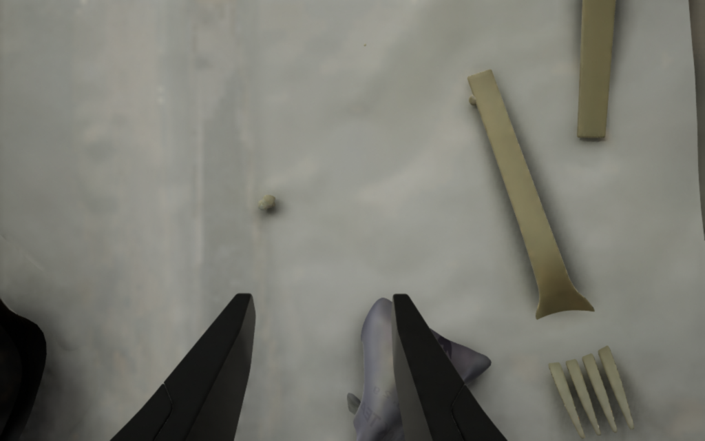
Of the beige utensil at (x=591, y=101) and the fork at (x=553, y=287), the fingertips are closer to the fork.
Seen from the wrist camera, the spot at pixel (x=622, y=372) is offset from the fingertips by 11.5 centimetres to the right.
The forward offset of the spot at pixel (x=389, y=169) from the gripper's fingertips along the tool axis is 8.7 centimetres.
